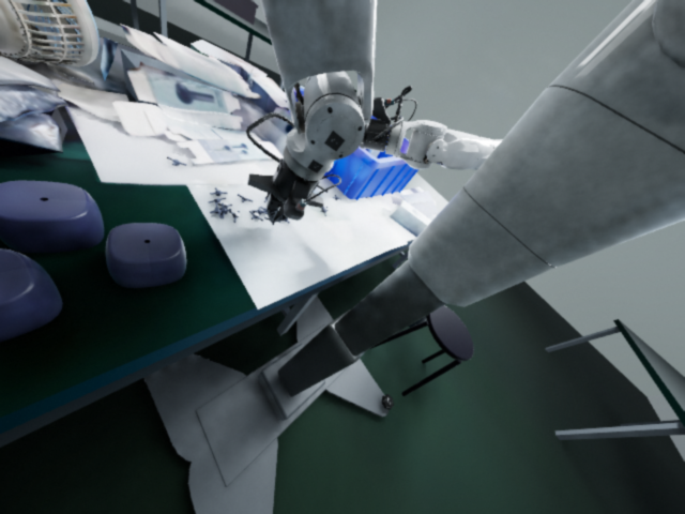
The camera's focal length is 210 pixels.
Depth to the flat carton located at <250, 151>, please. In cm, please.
63.4 centimeters.
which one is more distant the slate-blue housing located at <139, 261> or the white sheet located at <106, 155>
The white sheet.
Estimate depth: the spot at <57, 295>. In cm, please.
23.8 centimeters.
